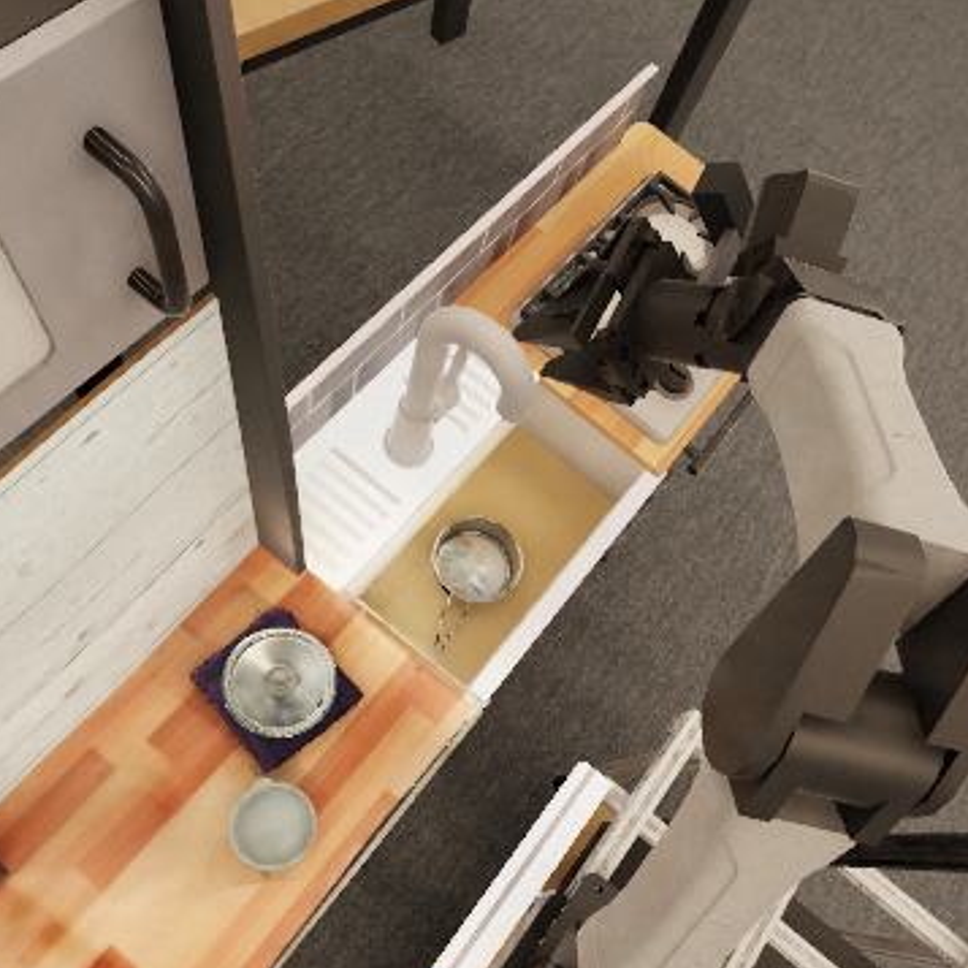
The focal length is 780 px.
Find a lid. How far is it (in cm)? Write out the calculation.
Position in the image: (286, 679)
Edge pixels: (222, 681), (335, 681)
Span in pixels = 335 - 222 = 113 px
True span ≈ 9.3 cm
Depth = focal length * true span / span in pixels = 780 * 9.3 / 113 = 64.2 cm
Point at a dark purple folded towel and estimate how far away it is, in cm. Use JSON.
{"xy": [253, 744], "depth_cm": 64.1}
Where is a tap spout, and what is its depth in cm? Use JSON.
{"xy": [465, 334], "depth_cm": 55.1}
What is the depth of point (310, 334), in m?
1.375
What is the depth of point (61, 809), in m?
0.612
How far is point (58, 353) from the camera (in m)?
0.321
